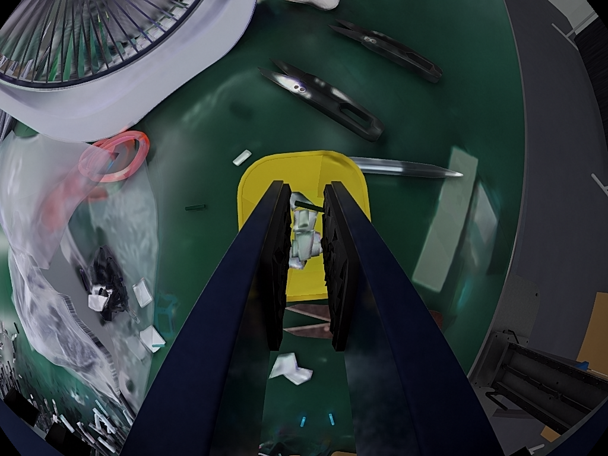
[request] What distance is the black thread snips near (329, 99) from the camera at, in mm? Reply in plain English.
[reply] The black thread snips near (329, 99) sits 152 mm from the camera.
[request] Please report the distance between the lens and the scrap near (306, 253). [mm] Reply in plain English.
[reply] The scrap near (306, 253) sits 139 mm from the camera.
[request] Give me the depth of the spot at pixel (345, 211). [mm] Reply in plain English.
[reply] The camera is separated from the spot at pixel (345, 211) by 60 mm.
[request] Depth reading at the clear plastic bag near (89, 184), in mm? Reply in plain English.
[reply] From the viewpoint of this photo, the clear plastic bag near (89, 184) is 105 mm away.
